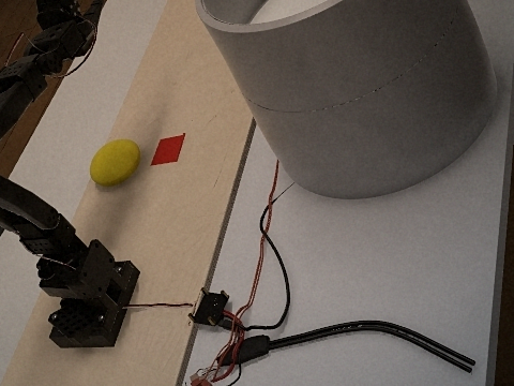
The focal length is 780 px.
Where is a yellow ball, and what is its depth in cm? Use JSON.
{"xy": [103, 167], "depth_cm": 104.3}
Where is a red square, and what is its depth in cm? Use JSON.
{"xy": [170, 152], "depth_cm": 103.6}
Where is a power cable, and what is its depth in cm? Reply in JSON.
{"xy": [284, 340], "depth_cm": 75.4}
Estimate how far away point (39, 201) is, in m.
0.81
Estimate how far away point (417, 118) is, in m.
0.75
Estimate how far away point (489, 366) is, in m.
0.65
